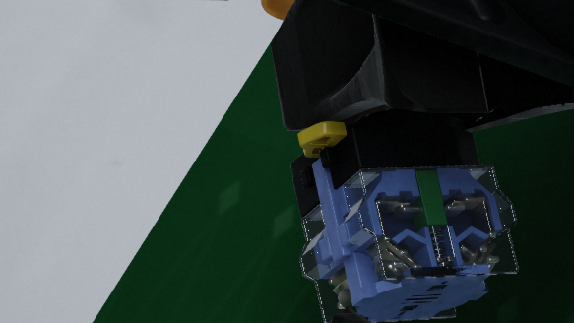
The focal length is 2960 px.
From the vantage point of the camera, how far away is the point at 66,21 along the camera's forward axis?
2.712 feet

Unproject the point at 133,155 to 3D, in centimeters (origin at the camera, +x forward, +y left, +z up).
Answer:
(79.8, 4.1, 0.2)

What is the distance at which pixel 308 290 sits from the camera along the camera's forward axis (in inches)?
27.05

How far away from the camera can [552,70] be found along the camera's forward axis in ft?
1.704

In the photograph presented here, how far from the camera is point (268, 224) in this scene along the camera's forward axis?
0.698m

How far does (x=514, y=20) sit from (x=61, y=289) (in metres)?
0.281

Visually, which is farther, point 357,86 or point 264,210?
point 264,210

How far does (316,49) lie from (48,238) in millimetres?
217

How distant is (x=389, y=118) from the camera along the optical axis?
1.910 feet

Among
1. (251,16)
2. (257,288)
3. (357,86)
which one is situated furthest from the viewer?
(251,16)

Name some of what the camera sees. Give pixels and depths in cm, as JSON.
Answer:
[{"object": "push button", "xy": [427, 217], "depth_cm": 57.7}]

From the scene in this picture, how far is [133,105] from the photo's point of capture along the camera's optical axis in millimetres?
808

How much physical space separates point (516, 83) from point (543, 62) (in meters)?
0.067

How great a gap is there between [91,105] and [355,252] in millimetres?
241

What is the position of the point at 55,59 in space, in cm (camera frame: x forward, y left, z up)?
(81.8, 6.4, 2.8)

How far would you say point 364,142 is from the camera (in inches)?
22.71

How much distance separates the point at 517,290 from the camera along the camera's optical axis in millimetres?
687

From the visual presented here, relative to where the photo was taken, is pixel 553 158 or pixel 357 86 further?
pixel 553 158
